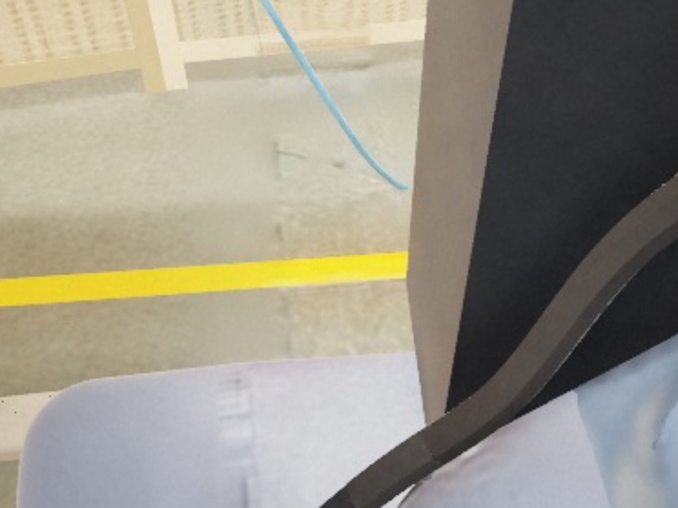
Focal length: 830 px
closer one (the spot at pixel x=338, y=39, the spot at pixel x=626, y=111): the spot at pixel x=626, y=111
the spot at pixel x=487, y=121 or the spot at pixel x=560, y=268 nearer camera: the spot at pixel x=487, y=121
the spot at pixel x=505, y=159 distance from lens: 26.6 cm
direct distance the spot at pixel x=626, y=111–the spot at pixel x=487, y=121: 4.3 cm
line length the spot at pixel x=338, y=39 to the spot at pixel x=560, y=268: 108.9 cm
